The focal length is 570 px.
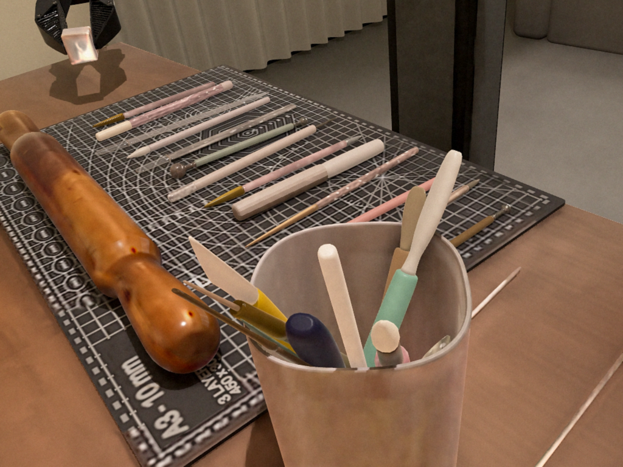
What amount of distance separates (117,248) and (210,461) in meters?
0.135

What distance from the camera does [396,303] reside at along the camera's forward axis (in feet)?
0.663

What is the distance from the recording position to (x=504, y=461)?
237 millimetres

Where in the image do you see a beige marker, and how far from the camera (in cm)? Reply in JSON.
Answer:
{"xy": [312, 174], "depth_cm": 42.1}

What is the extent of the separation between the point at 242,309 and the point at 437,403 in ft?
0.220

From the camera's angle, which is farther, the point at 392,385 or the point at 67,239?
the point at 67,239

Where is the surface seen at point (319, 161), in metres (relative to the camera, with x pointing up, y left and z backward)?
(0.058, -0.007, -0.460)

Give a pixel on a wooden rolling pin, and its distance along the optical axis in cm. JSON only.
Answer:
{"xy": [143, 282], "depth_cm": 30.0}

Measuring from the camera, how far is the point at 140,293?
0.964ft

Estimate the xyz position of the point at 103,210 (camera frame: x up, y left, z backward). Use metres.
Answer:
(0.014, 0.131, -0.359)

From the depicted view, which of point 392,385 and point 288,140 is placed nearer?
point 392,385

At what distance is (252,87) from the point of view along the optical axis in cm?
61.2

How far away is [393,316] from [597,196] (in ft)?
5.421

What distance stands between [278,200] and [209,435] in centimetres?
19.0

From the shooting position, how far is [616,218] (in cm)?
155.1

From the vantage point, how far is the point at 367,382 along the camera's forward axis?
0.533 ft

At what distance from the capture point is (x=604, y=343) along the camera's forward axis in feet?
0.918

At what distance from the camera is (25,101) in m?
0.674

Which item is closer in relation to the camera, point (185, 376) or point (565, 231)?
point (185, 376)
